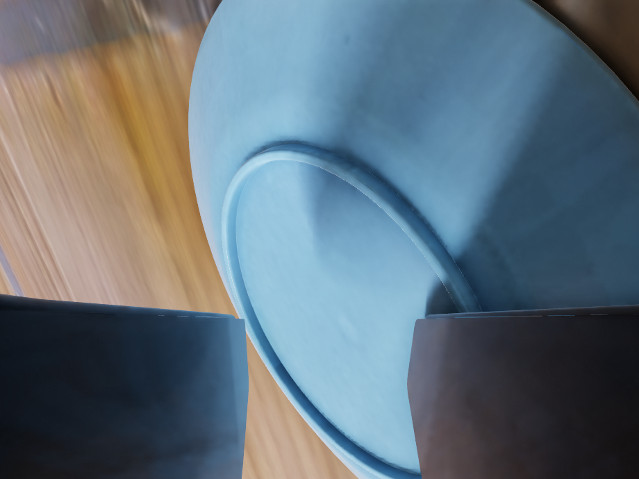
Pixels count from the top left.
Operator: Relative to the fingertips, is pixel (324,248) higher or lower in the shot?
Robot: In the shot, pixel (324,248) appears higher than the fingertips.
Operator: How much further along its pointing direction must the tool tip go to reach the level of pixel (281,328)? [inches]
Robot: Still 1.0 in.
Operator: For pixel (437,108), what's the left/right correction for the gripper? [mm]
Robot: About 10 mm to the right.
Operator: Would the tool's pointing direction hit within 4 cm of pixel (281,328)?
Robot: yes
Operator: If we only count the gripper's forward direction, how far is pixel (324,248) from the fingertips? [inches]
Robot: Roughly 0.6 in ahead of the tips.
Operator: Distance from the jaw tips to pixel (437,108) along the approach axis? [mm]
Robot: 6 mm from the fingertips.
